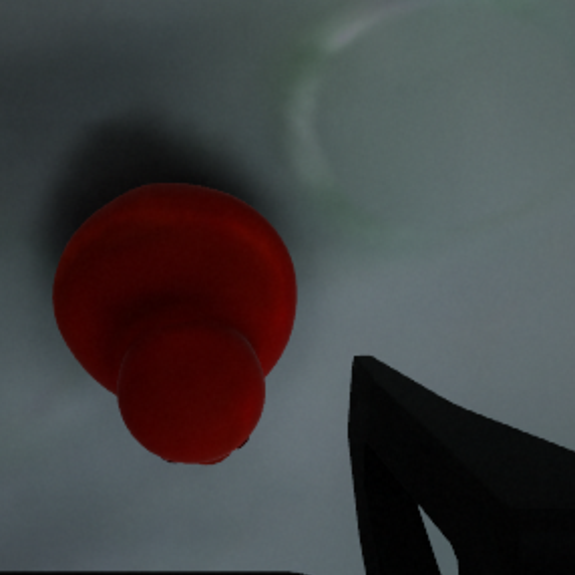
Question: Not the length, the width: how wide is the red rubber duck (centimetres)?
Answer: 4.7 centimetres

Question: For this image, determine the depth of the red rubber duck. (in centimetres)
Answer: 24.2 centimetres

